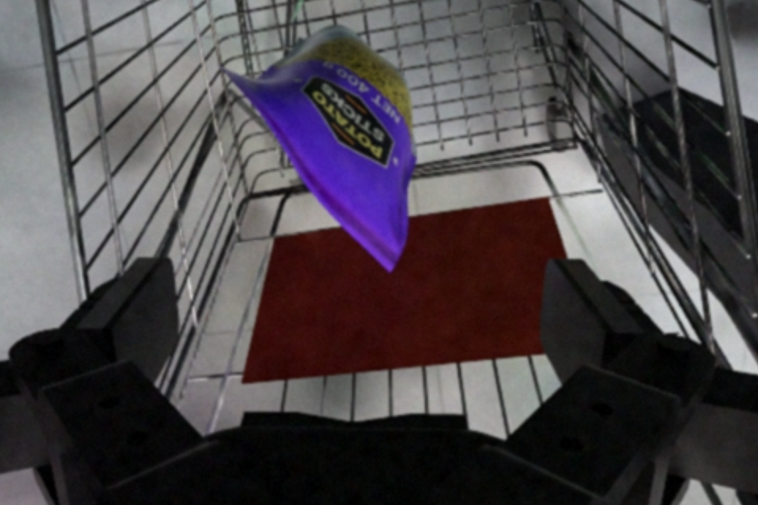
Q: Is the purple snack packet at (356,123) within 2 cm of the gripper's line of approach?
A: no
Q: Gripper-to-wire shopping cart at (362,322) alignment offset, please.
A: right by 0.2 cm, down by 19.2 cm
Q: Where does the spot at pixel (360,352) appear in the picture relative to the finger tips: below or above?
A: below
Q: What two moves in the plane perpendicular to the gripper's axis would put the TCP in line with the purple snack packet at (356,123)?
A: left by 0.5 cm, down by 3.1 cm
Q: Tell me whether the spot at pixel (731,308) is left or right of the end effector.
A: right
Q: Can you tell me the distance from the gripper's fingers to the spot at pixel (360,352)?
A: 37.7 cm
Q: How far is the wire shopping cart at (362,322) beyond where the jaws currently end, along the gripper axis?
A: 34.6 cm
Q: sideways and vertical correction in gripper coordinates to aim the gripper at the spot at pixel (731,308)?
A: right by 22.7 cm, down by 11.3 cm
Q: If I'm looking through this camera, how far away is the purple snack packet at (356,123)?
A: 52.7 cm
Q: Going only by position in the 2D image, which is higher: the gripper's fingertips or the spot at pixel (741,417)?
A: the gripper's fingertips
